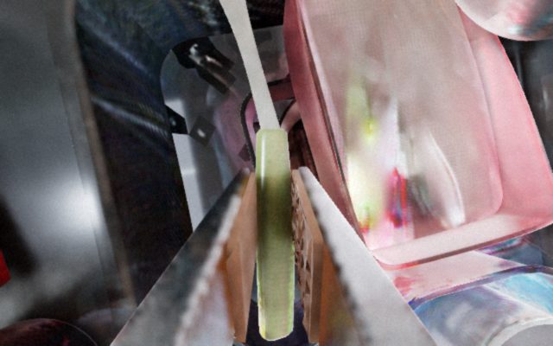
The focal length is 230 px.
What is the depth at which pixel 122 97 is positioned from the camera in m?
0.17

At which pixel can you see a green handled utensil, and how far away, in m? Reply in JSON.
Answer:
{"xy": [270, 271], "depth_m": 0.082}

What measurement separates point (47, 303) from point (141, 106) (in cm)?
14.9

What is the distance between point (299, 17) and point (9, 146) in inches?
7.61

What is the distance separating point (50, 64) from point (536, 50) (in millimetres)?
323

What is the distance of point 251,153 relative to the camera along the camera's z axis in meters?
0.21

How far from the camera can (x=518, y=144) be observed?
16.2 centimetres

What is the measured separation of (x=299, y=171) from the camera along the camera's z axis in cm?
8.3

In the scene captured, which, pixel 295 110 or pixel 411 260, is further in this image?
pixel 295 110

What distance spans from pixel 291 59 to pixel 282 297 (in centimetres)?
16.8

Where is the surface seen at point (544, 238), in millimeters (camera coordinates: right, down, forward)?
(197, 48, 168)

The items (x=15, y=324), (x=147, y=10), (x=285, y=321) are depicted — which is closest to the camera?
(x=285, y=321)

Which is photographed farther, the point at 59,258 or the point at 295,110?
the point at 295,110

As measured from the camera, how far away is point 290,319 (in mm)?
86

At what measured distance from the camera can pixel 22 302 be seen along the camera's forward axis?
0.14 meters

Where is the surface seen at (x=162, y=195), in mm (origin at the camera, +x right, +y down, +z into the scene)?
(-99, 20, 198)

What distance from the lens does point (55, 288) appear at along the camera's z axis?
0.464ft

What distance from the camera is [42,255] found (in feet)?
0.46
